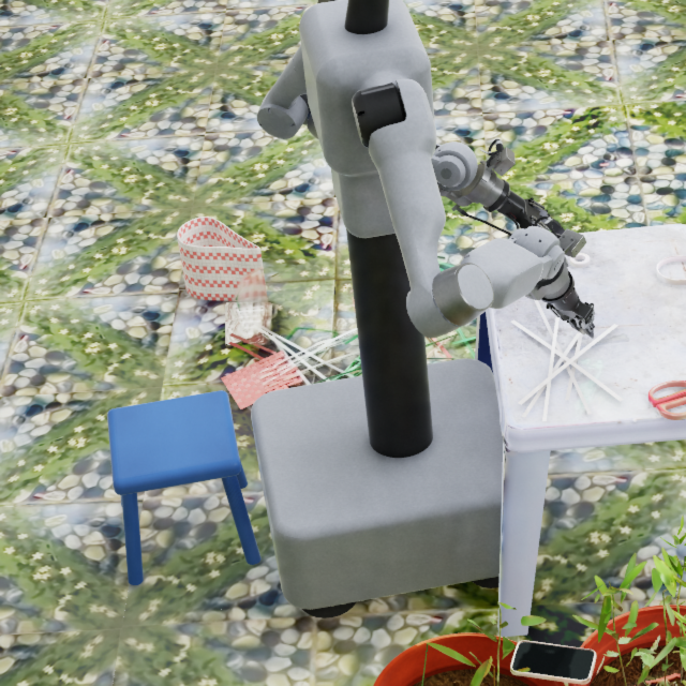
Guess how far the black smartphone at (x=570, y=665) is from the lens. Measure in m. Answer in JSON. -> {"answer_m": 3.22}
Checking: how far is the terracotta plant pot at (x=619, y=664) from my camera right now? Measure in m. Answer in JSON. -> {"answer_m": 3.32}
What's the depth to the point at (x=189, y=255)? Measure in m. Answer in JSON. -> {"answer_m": 4.65}
